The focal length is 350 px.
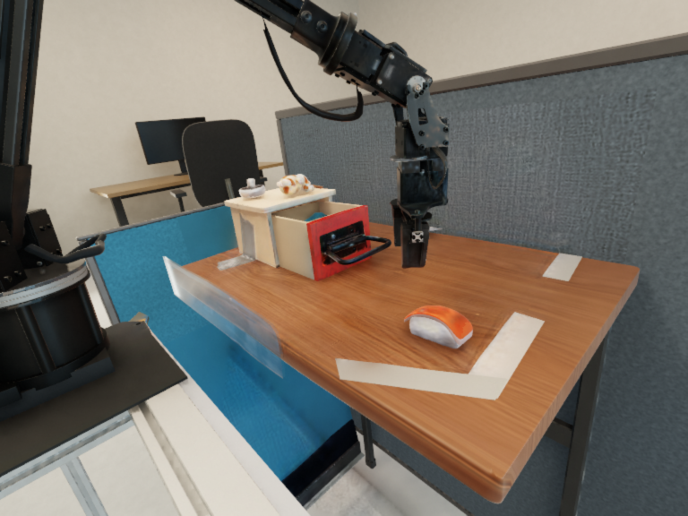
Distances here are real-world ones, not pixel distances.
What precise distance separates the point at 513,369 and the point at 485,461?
0.327 ft

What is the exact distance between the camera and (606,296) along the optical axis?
1.295 feet

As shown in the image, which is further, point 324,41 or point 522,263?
point 522,263

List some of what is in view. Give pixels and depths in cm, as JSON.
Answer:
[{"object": "drawer", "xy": [347, 237], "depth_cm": 53.1}, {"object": "white stuffed toy", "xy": [294, 188], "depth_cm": 60.6}]

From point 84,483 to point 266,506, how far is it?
1.672ft

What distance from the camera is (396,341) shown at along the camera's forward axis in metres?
0.359

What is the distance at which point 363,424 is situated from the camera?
1.051 metres

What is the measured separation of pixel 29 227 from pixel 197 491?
0.258m

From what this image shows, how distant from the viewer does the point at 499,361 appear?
31.4 cm

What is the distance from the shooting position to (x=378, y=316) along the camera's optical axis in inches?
16.07

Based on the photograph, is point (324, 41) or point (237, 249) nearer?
point (324, 41)

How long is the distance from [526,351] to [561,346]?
0.109ft

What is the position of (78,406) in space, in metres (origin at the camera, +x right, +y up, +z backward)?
(-0.207, -0.115, -0.276)

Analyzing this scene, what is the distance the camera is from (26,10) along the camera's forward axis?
0.788 feet

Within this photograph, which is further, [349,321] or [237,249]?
[237,249]

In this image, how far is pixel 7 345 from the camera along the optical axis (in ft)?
0.875

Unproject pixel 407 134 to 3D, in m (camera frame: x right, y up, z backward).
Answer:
(0.059, 0.115, -0.331)

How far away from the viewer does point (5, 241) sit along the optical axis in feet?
0.853
